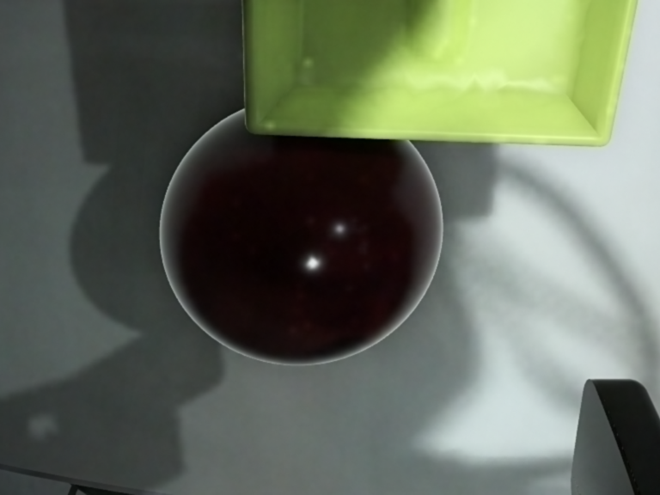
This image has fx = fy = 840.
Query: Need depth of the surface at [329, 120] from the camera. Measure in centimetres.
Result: 12 centimetres or so.
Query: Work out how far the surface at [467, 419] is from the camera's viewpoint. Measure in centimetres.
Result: It's 22 centimetres away.
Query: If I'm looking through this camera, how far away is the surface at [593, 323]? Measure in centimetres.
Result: I'd estimate 20 centimetres.
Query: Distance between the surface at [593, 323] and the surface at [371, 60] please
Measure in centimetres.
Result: My estimate is 11 centimetres.
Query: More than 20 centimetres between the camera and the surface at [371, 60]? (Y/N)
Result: N.
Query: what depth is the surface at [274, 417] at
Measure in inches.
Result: 9 inches from the camera.
